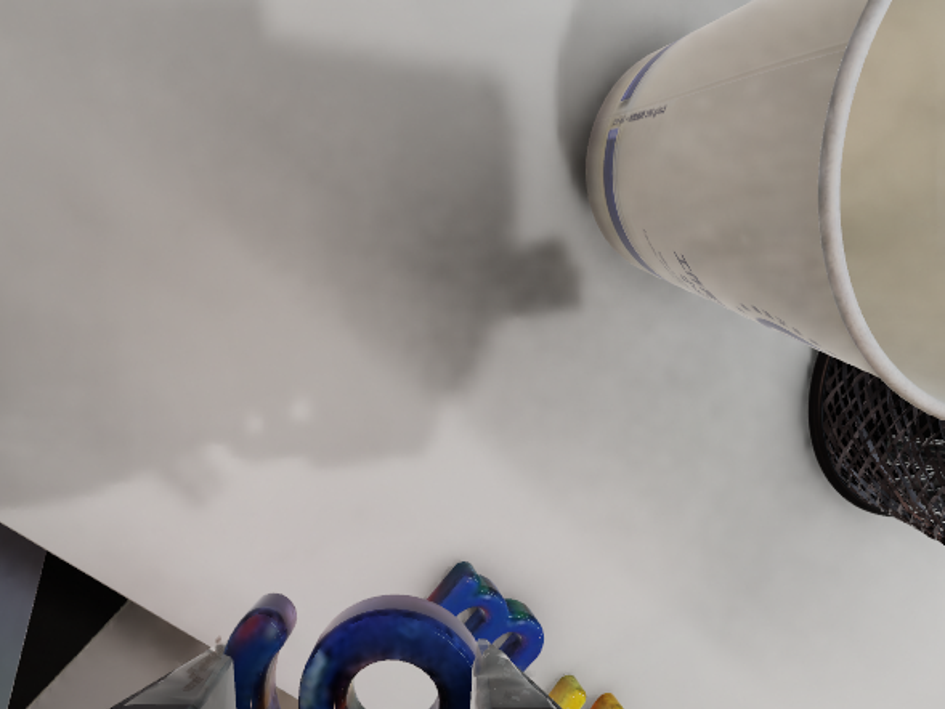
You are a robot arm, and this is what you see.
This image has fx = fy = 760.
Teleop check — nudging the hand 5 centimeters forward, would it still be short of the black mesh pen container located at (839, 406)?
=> yes
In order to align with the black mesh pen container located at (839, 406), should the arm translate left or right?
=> My answer: right.
